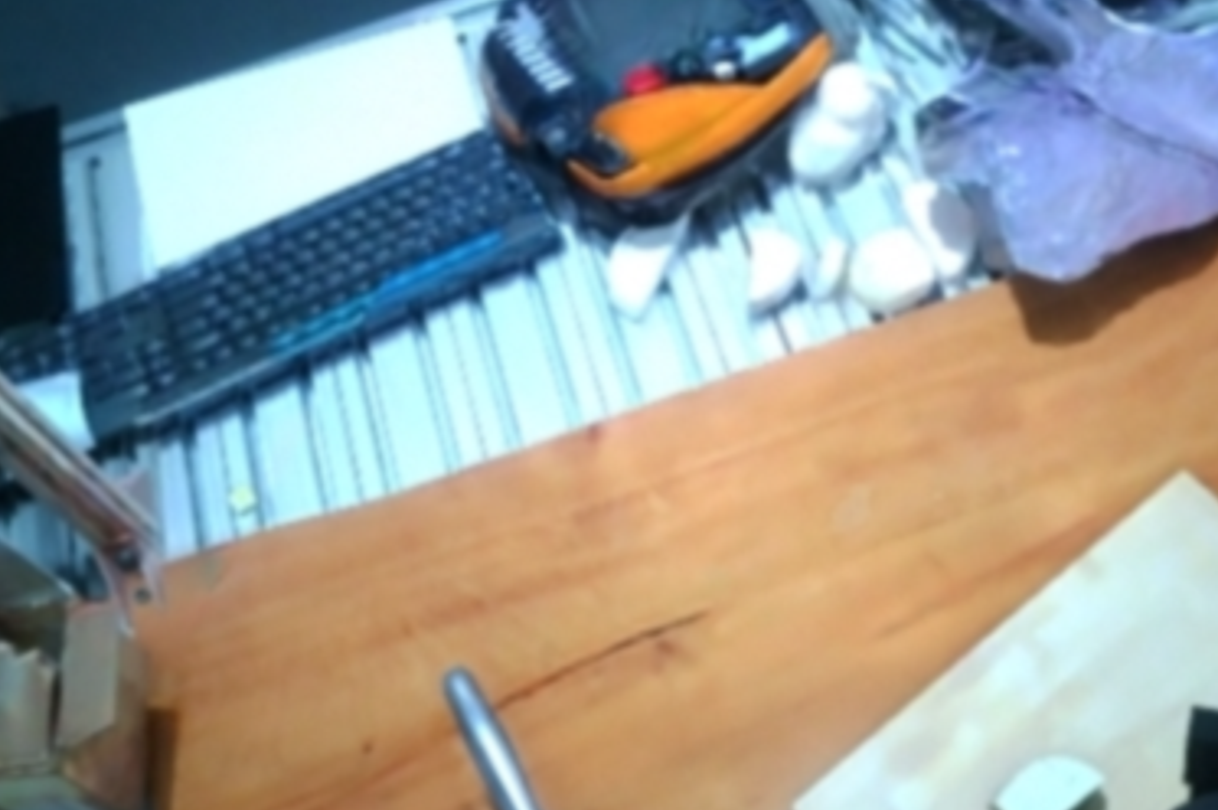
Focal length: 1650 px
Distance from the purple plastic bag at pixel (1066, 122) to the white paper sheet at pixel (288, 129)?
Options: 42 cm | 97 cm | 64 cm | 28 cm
64 cm

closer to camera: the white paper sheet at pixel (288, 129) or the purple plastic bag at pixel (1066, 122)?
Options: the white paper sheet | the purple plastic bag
the purple plastic bag

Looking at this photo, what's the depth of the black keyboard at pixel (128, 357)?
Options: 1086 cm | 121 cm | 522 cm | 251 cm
121 cm

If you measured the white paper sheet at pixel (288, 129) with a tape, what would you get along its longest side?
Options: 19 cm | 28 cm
28 cm

